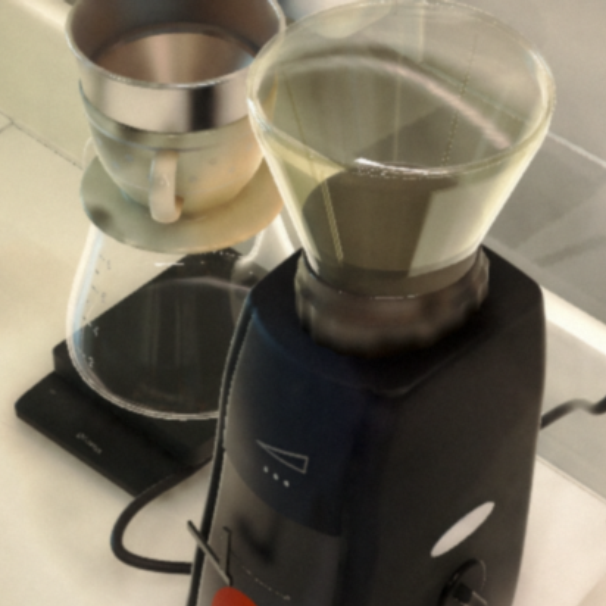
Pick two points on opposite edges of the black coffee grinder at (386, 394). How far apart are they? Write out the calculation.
True size ≈ 14.9 cm
Opposite edges: (223, 373), (541, 415)
Apparent size = sqrt((541 - 223)^2 + (415 - 373)^2) = 321 px
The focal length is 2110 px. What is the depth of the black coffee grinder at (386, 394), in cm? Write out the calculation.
Distance from the camera = focal length * true size / apparent size = 2110 * 14.9 / 321 = 97.9 cm
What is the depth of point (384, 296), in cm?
89.4
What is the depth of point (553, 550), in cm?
114.1
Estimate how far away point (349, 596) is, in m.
0.954
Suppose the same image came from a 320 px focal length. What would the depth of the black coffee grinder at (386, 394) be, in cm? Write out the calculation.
Distance from the camera = focal length * true size / apparent size = 320 * 14.9 / 321 = 14.9 cm
